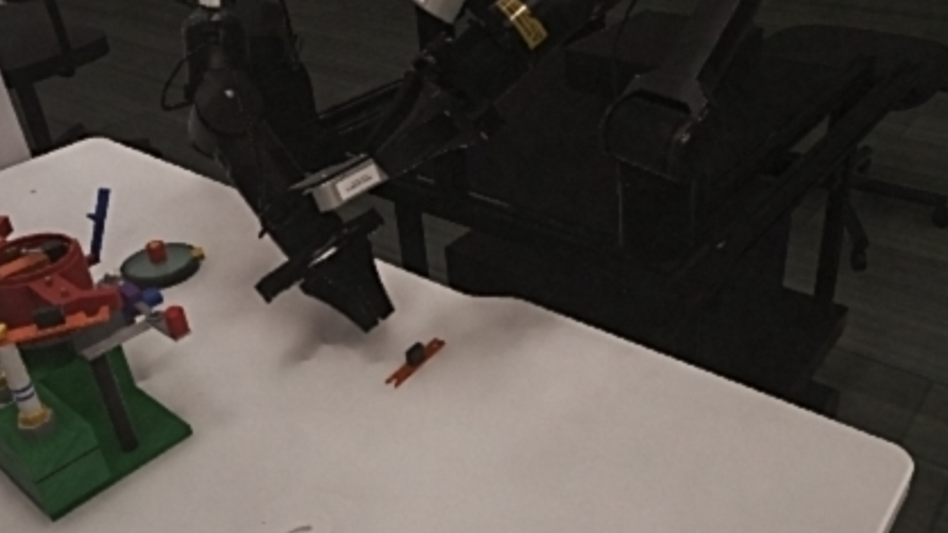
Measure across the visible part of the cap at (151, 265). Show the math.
Real span ≈ 8.5 cm
Opposite edges: (122, 265), (201, 265)
Apparent span = 201 − 122 = 79 px
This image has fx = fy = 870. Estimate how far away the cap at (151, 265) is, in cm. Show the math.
Distance from the camera = focal length × real span ÷ apparent span = 870 × 8.5 ÷ 79 = 93.6 cm
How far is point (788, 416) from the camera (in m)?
0.720
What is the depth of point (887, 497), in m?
0.641
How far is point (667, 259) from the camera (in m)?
0.850
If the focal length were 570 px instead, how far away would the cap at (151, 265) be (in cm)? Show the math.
Distance from the camera = focal length × real span ÷ apparent span = 570 × 8.5 ÷ 79 = 61.3 cm
